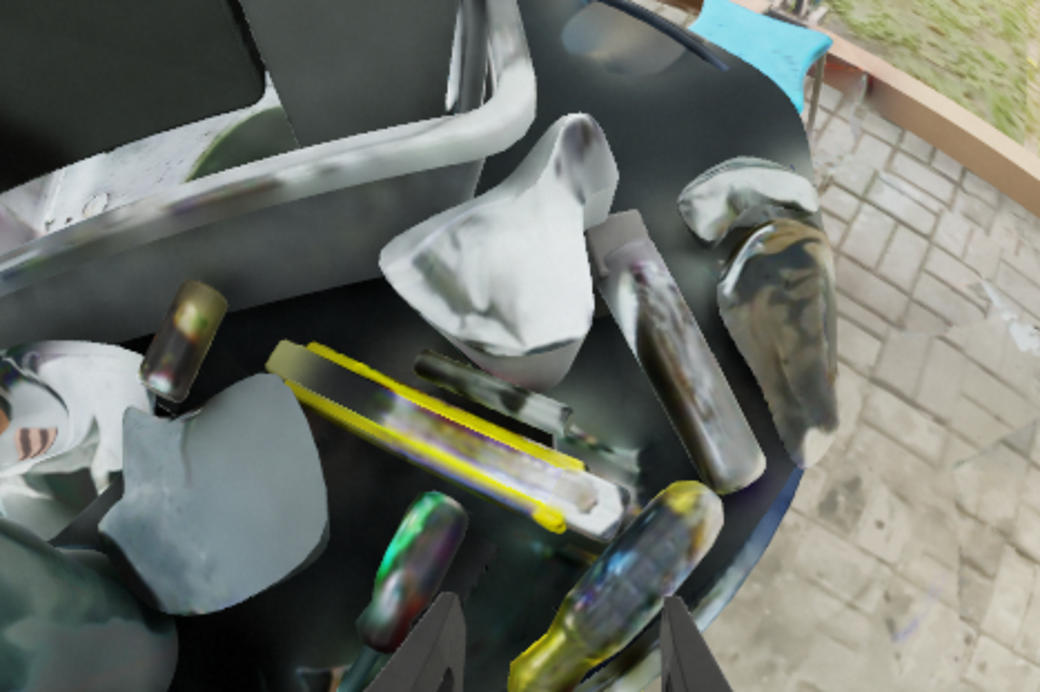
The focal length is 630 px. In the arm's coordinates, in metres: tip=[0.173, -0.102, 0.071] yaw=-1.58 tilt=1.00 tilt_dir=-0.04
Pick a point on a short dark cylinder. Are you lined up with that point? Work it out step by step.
Short dark cylinder: pixel (194, 337)
Spot straight below the gripper: (564, 627)
Error right in the picture ≈ -0.148 m
Error up in the picture ≈ 0.096 m
Picture right, in the arm's axes = (cos(yaw), sin(yaw)) = (cos(-1.58), sin(-1.58)) = (-0.009, -1.000)
Picture up, in the arm's axes = (-sin(yaw), cos(yaw)) = (1.000, -0.009)
Move = error right × picture right + error up × picture up = -0.148 × (-0.009, -1.000) + 0.096 × (1.000, -0.009) = (0.097, 0.147) m
New position = tip + move = (0.173, -0.102) + (0.097, 0.147) = (0.270, 0.045) m
Distance to move = √(0.097² + 0.147²) = 0.176 m
Lined up (within 0.02 m)? 0.176 ≥ 0.02, so no
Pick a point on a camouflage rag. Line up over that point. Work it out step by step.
Camouflage rag: pixel (796, 363)
Spot straight below the gripper: (564, 627)
Error right in the picture ≈ 0.098 m
Error up in the picture ≈ 0.108 m
Picture right, in the arm's axes = (cos(yaw), sin(yaw)) = (cos(-1.58), sin(-1.58)) = (-0.009, -1.000)
Picture up, in the arm's axes = (-sin(yaw), cos(yaw)) = (1.000, -0.009)
Move = error right × picture right + error up × picture up = 0.098 × (-0.009, -1.000) + 0.108 × (1.000, -0.009) = (0.107, -0.099) m
New position = tip + move = (0.173, -0.102) + (0.107, -0.099) = (0.280, -0.201) m
Distance to move = √(0.107² + (-0.099)²) = 0.146 m
Lined up already (within 0.02 m)? 0.146 ≥ 0.02, so no
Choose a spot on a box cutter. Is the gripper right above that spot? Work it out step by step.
Box cutter: pixel (524, 463)
Spot straight below the gripper: (564, 627)
Error right in the picture ≈ -0.015 m
Error up in the picture ≈ 0.057 m
Picture right, in the arm's axes = (cos(yaw), sin(yaw)) = (cos(-1.58), sin(-1.58)) = (-0.009, -1.000)
Picture up, in the arm's axes = (-sin(yaw), cos(yaw)) = (1.000, -0.009)
Move = error right × picture right + error up × picture up = -0.015 × (-0.009, -1.000) + 0.057 × (1.000, -0.009) = (0.057, 0.014) m
New position = tip + move = (0.173, -0.102) + (0.057, 0.014) = (0.230, -0.088) m
Distance to move = √(0.057² + 0.014²) = 0.059 m
Lined up (within 0.02 m)? 0.059 ≥ 0.02, so no
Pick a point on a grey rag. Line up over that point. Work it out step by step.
Grey rag: pixel (190, 519)
Spot straight below the gripper: (564, 627)
Error right in the picture ≈ -0.133 m
Error up in the picture ≈ 0.025 m
Picture right, in the arm's axes = (cos(yaw), sin(yaw)) = (cos(-1.58), sin(-1.58)) = (-0.009, -1.000)
Picture up, in the arm's axes = (-sin(yaw), cos(yaw)) = (1.000, -0.009)
Move = error right × picture right + error up × picture up = -0.133 × (-0.009, -1.000) + 0.025 × (1.000, -0.009) = (0.026, 0.133) m
New position = tip + move = (0.173, -0.102) + (0.026, 0.133) = (0.199, 0.031) m
Distance to move = √(0.026² + 0.133²) = 0.136 m
Lined up already (within 0.02 m)? 0.136 ≥ 0.02, so no
